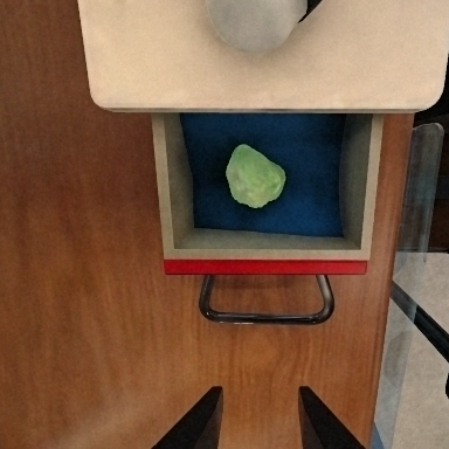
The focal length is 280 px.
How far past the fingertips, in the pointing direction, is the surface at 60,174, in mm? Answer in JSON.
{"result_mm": 137}

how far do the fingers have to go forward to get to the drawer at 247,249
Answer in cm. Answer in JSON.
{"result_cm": 5.0}

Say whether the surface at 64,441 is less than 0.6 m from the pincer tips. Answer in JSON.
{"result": true}

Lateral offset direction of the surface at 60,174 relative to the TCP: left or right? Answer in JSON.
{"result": "left"}

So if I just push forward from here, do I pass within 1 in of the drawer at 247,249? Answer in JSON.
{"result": false}

